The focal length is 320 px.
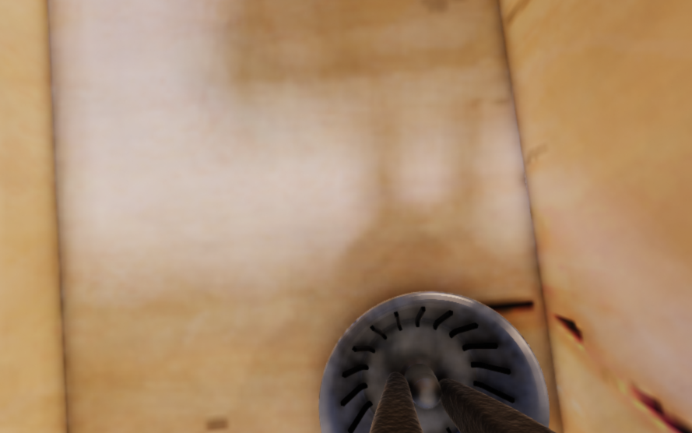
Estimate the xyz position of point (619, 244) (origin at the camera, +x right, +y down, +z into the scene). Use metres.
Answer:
(0.085, 0.009, 0.101)

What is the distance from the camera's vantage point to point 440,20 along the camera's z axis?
0.499ft

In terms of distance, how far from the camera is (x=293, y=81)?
15.1 cm

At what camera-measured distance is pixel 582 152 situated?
0.367 ft

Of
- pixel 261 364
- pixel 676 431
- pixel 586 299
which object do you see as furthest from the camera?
pixel 261 364

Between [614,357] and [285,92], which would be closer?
[614,357]

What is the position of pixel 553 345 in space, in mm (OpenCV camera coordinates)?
(90, 56, 142)

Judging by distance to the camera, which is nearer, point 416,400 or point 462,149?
point 416,400

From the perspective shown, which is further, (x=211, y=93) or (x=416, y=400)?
(x=211, y=93)

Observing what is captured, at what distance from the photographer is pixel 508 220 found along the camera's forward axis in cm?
14.7

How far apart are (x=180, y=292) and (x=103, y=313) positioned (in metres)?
0.037

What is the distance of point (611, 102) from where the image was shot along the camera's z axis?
0.098 metres

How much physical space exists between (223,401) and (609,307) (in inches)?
6.11

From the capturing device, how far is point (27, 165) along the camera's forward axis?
13.6 cm

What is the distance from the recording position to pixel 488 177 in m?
0.148

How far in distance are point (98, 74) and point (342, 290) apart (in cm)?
15.6

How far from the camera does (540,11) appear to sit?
12.4cm

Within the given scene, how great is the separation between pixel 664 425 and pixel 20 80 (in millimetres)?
264

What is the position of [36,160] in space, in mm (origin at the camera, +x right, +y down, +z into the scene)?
(-139, -25, 140)

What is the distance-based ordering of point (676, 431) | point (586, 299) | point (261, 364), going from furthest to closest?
point (261, 364), point (586, 299), point (676, 431)

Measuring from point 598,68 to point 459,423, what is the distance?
12.2cm

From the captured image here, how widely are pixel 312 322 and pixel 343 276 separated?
25 millimetres

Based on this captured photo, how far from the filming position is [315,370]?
144mm
